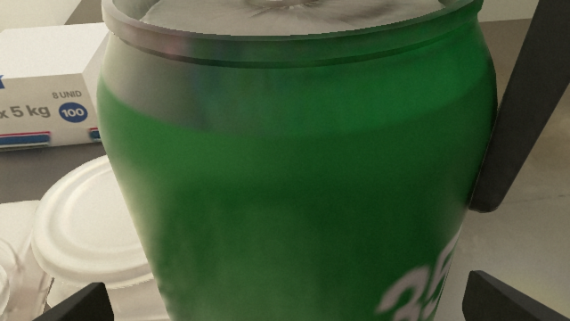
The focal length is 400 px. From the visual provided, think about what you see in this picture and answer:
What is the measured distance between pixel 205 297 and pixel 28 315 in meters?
0.422

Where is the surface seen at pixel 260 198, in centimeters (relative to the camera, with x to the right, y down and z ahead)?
(-0.3, 0.4, 4.5)

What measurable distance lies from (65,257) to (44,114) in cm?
49.9

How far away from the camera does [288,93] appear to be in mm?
42

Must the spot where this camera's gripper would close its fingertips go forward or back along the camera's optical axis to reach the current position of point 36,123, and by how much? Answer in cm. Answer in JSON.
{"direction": "forward", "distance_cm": 56.9}

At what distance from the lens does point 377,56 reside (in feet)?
0.138

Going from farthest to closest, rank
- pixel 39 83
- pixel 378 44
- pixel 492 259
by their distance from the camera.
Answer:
pixel 492 259 > pixel 39 83 > pixel 378 44

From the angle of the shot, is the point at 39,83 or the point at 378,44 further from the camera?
the point at 39,83

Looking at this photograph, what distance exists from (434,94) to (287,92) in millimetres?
17

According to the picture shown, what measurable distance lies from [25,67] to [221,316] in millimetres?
748

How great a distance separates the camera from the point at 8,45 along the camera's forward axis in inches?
29.25

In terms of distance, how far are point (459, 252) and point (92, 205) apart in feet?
4.852

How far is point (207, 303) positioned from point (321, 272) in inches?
0.80

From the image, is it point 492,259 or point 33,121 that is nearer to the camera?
point 33,121

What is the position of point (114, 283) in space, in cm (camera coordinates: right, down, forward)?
(-11.0, 7.9, 25.9)

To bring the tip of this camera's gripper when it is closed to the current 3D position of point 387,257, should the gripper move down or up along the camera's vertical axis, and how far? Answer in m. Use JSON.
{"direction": "up", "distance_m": 0.023}

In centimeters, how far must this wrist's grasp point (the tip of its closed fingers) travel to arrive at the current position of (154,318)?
22.9

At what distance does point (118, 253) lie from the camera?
10.63 inches

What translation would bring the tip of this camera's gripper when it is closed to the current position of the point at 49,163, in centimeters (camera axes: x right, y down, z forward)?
(-39.2, -3.1, 56.1)

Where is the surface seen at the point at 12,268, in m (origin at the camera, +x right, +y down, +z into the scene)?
(-0.273, 0.109, 0.405)

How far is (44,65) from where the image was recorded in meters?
0.663

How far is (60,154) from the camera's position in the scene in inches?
27.10

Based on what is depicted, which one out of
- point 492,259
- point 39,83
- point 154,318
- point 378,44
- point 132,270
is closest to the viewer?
point 378,44

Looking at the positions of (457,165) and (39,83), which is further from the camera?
(39,83)

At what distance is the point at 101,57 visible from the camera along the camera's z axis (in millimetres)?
731

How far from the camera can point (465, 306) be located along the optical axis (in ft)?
0.356

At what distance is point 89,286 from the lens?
10.1 centimetres
